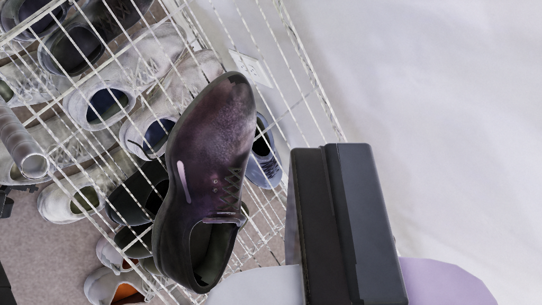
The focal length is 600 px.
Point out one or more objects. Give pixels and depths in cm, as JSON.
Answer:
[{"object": "dark sneaker", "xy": [205, 174], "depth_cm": 81.1}, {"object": "wire shoe rack", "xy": [10, 125], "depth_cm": 49.6}]

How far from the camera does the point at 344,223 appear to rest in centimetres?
8.1

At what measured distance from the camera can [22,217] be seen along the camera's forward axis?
4.480 ft

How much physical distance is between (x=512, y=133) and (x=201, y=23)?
796mm

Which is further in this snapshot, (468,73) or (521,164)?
(521,164)

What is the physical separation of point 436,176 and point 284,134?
1.741ft

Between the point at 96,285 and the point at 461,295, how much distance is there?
1.504 m

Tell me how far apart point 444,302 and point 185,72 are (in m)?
1.207

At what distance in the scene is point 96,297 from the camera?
1463 mm

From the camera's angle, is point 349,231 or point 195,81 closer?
point 349,231

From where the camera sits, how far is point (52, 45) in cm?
105.9

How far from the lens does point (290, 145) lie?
1.440m

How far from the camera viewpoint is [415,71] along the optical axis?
0.776 m

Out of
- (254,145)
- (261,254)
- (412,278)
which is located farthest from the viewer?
(261,254)

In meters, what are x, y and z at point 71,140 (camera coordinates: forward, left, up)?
(1.287, 0.430, 0.027)

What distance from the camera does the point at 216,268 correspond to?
2.848 feet

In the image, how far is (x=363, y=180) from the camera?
0.293 ft

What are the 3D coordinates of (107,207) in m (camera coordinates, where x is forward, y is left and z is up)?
(1.280, 0.350, -0.117)
